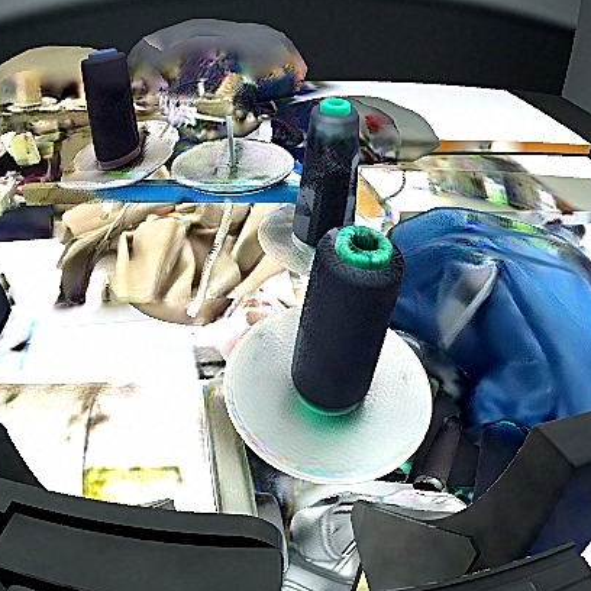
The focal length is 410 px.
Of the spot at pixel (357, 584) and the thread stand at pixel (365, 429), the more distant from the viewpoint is the spot at pixel (357, 584).
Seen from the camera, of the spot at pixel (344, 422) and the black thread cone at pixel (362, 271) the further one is the spot at pixel (344, 422).
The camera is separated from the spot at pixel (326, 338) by 18 centimetres.
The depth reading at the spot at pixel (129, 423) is 21 centimetres.
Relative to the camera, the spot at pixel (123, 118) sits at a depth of 38 centimetres.
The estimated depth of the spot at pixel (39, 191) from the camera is 34 centimetres.
